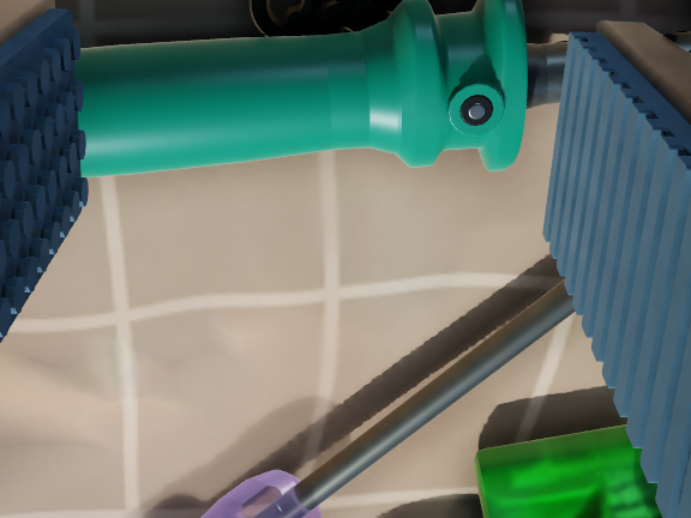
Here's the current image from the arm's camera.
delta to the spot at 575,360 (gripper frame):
right: 5 cm, then down: 7 cm, then forward: 7 cm
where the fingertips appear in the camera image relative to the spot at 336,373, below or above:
above
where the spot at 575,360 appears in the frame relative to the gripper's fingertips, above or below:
below
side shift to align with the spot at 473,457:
right: 3 cm
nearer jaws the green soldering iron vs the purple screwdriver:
the green soldering iron
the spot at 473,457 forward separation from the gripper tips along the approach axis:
7 cm
